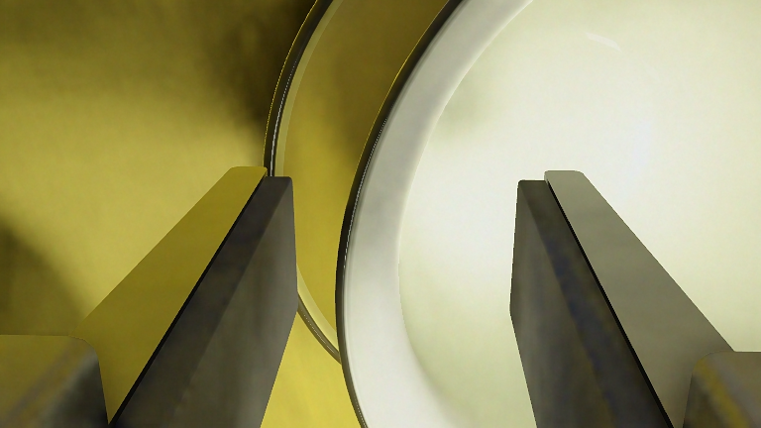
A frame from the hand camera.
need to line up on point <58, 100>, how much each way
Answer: Adjust 5.5 centimetres to the left and 1.0 centimetres up.
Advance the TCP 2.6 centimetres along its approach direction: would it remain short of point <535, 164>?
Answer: yes
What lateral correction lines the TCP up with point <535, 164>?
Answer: From here, 2.2 centimetres to the right.
